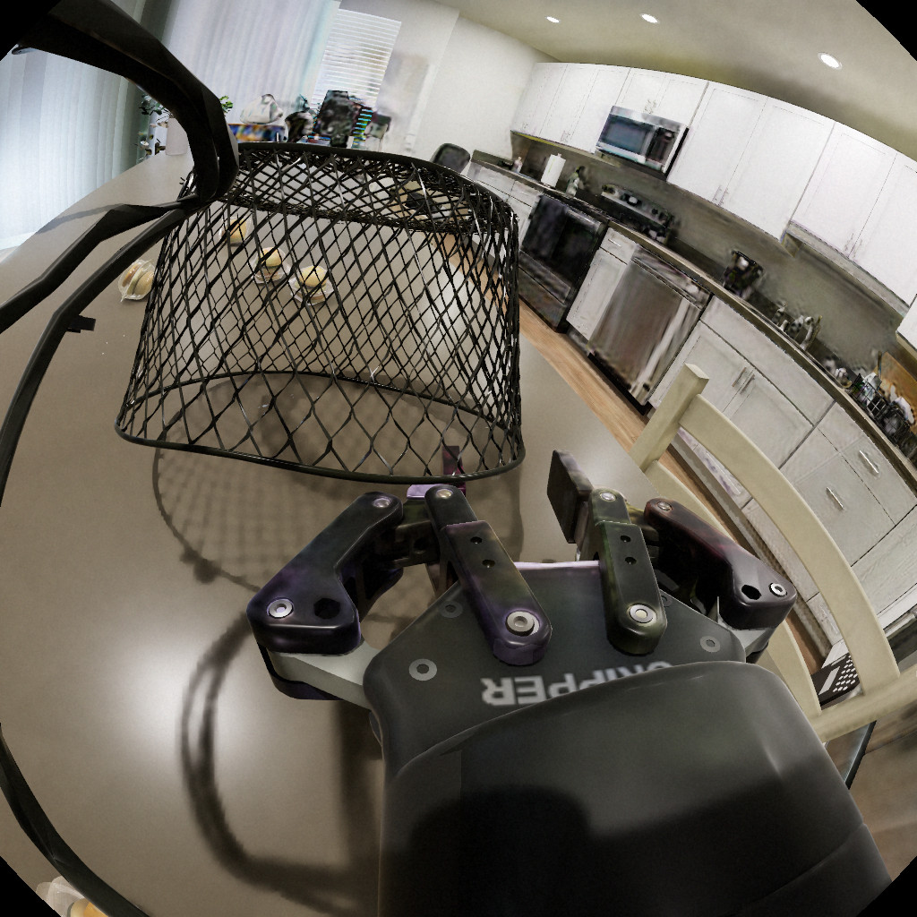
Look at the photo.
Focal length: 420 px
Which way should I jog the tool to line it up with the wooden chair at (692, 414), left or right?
right
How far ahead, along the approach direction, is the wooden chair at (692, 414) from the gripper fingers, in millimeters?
approximately 245 millimeters
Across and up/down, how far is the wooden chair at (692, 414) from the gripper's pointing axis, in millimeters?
263 millimeters right, 58 millimeters down
